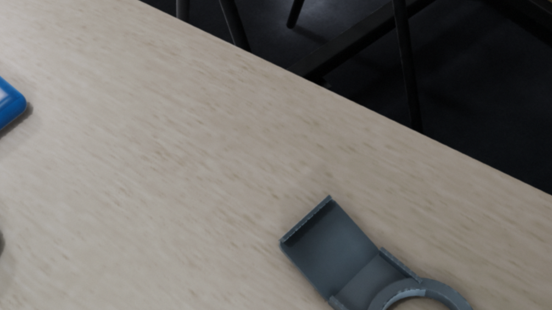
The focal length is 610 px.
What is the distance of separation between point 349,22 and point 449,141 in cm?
43.7

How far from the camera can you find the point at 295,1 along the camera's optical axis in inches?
57.81

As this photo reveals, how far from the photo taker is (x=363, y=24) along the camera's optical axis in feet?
4.590

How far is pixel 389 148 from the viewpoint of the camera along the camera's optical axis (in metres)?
0.448

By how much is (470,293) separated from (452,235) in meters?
0.041

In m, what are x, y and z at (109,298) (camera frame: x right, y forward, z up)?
(-0.111, 0.405, -0.095)

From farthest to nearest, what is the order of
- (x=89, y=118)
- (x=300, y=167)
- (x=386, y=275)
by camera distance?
1. (x=89, y=118)
2. (x=300, y=167)
3. (x=386, y=275)

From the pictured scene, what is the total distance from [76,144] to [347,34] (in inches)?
39.12

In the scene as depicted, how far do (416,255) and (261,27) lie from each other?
1291 mm

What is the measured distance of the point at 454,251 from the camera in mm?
398

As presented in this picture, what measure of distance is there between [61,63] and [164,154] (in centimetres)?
15.0

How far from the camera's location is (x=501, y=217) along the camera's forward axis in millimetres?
407

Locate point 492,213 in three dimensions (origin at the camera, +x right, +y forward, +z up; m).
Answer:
(0.143, 0.410, -0.039)

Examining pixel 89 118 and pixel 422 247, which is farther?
pixel 89 118

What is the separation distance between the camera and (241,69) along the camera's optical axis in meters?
0.509

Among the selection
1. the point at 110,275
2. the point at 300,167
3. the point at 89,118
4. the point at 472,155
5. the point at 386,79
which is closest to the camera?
the point at 110,275

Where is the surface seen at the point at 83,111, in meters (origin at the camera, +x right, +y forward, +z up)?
(-0.159, 0.503, 0.036)

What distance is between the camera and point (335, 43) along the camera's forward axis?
4.510 feet

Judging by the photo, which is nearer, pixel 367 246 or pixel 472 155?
pixel 367 246

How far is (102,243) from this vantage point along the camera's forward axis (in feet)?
1.409

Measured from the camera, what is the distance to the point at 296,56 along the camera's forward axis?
60.84 inches

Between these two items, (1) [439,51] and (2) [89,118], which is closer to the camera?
(2) [89,118]

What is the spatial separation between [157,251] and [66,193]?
0.304ft
